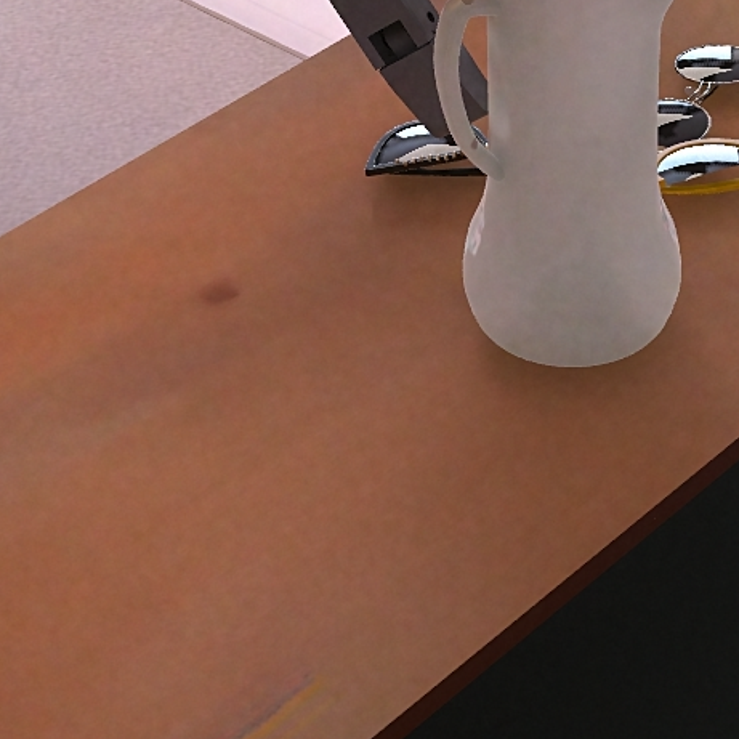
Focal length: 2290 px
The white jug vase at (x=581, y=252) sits 41.9 inches from the camera.
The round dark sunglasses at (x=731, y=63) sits 51.1 inches from the camera.
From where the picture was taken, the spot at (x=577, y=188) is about 41.2 inches away.
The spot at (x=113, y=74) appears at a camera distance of 113.1 inches.
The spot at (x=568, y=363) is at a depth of 43.3 inches.
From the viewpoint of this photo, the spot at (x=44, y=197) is 104.9 inches away.
